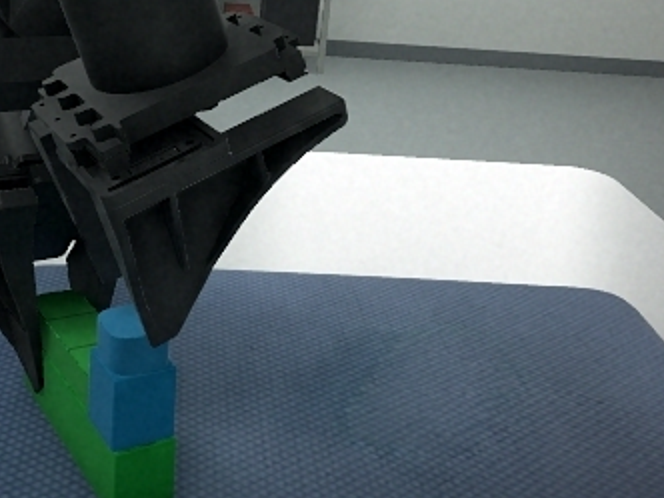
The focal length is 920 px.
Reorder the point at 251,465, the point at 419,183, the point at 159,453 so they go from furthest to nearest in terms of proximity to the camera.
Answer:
1. the point at 419,183
2. the point at 251,465
3. the point at 159,453

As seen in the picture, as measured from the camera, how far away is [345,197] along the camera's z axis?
92.6 centimetres

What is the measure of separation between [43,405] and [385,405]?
19.8 centimetres

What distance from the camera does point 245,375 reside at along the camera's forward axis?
56.3cm

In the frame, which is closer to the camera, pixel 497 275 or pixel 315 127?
pixel 315 127

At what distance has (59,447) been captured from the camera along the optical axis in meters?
0.477

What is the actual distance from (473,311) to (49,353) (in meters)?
0.319

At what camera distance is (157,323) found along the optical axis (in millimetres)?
367

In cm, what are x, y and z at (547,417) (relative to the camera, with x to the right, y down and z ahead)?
(12.6, 9.9, 56.3)

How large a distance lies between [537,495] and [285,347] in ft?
0.601

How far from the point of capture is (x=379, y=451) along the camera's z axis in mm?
511

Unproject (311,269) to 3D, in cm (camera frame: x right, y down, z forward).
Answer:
(-1.8, 1.6, 76.5)

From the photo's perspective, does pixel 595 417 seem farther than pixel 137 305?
Yes

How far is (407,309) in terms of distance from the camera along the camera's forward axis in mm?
669

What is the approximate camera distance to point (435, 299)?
689mm

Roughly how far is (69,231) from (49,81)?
0.167 metres

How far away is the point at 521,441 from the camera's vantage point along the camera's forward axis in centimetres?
53.7
